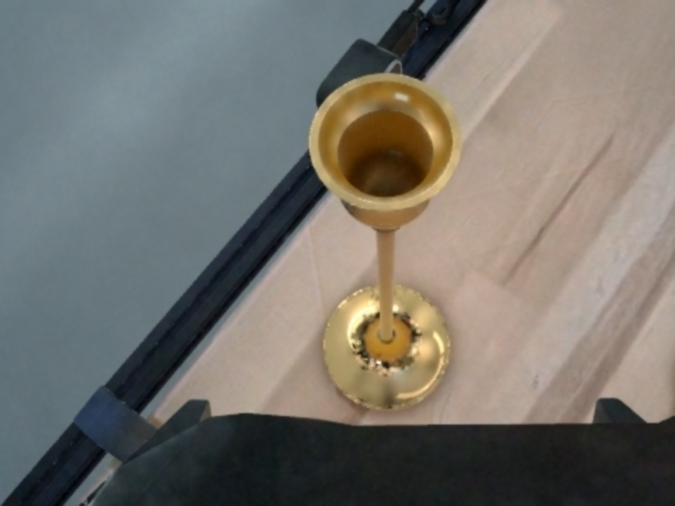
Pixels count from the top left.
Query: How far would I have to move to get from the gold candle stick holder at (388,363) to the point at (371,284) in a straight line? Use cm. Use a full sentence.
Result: The point at (371,284) lies at a distance from the gold candle stick holder at (388,363) of about 5.0 centimeters.
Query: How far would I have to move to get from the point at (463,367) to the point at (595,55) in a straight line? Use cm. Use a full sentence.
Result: The point at (595,55) lies at a distance from the point at (463,367) of about 21.1 centimeters.
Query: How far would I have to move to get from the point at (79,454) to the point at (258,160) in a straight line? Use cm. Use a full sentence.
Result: The point at (258,160) lies at a distance from the point at (79,454) of about 101.4 centimeters.
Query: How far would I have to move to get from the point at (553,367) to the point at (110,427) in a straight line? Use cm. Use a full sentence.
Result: The point at (110,427) lies at a distance from the point at (553,367) of about 23.2 centimeters.
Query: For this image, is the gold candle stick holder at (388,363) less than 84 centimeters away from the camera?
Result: Yep.
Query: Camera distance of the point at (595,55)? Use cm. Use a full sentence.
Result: From the viewpoint of this photo, the point at (595,55) is 42.7 centimeters away.
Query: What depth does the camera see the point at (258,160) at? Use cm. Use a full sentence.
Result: The distance from the camera to the point at (258,160) is 134.8 centimeters.
